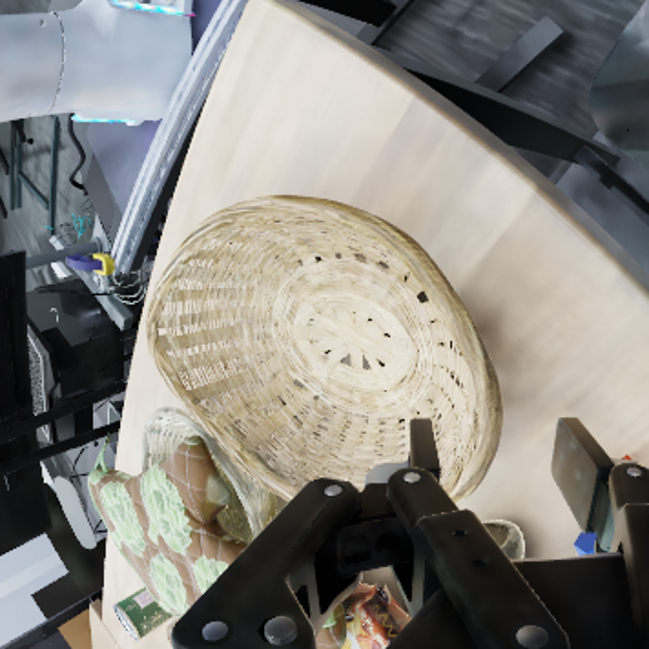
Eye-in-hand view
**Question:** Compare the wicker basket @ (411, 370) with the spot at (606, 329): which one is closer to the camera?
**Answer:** the spot at (606, 329)

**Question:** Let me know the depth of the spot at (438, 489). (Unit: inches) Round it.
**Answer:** 4in

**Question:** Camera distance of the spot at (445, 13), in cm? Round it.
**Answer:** 119cm

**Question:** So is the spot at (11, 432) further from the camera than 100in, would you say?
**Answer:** no

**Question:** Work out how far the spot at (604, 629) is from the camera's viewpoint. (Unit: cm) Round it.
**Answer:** 6cm

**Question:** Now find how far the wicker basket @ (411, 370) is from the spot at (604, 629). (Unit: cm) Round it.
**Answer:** 21cm

